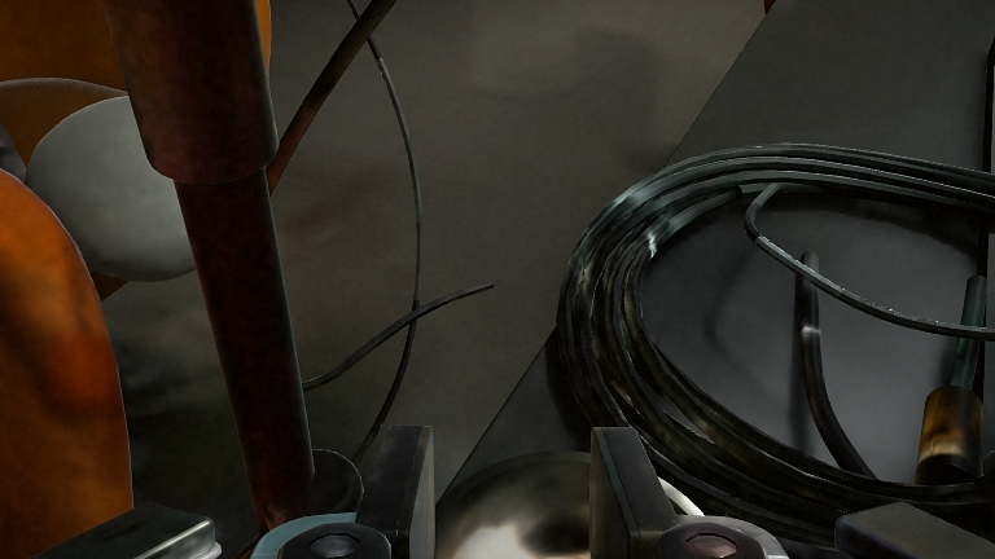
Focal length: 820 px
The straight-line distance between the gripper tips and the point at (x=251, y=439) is 6.6 centimeters.
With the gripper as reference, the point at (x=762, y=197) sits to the right.
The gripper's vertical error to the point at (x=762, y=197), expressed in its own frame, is 3.1 centimeters up.
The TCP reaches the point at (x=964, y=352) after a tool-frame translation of 14.3 centimeters to the right, 1.2 centimeters down and 12.3 centimeters forward.
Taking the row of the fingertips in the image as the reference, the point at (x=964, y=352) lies above it.
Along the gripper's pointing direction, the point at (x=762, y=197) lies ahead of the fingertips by 19.4 centimeters.
